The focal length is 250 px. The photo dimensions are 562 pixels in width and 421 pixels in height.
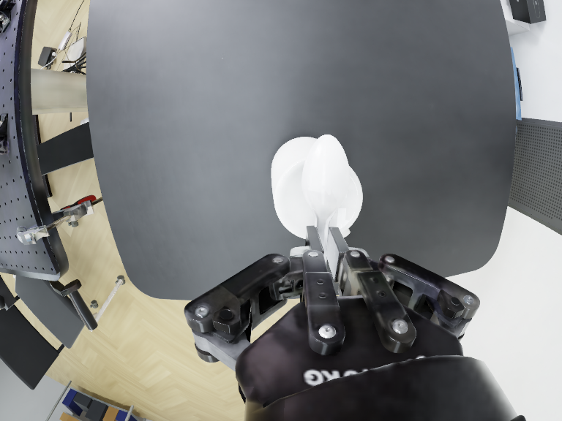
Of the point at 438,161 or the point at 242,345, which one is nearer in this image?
the point at 242,345

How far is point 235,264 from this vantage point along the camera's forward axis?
0.352m

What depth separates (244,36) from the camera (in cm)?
24.7

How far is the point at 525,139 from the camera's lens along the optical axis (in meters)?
0.503

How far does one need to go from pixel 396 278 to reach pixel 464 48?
1.202 ft

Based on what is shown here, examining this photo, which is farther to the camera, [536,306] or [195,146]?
[536,306]

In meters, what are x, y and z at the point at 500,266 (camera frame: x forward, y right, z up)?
(0.646, 0.819, -0.209)

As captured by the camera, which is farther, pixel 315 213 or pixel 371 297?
pixel 315 213

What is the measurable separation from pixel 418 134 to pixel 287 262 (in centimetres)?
27.7

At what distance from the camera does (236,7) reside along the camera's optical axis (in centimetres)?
23.3

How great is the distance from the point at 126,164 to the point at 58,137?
3.066 ft

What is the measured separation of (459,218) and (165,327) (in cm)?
169.5

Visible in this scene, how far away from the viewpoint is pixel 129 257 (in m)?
0.353

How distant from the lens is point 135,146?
29.3 centimetres

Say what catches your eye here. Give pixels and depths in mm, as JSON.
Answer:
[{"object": "white spoon", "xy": [331, 156], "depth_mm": 142}]

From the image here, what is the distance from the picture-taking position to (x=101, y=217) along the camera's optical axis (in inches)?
44.95

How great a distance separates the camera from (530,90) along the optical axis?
1.405 feet

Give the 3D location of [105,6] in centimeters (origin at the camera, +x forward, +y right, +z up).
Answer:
(21.5, -26.7, 31.1)
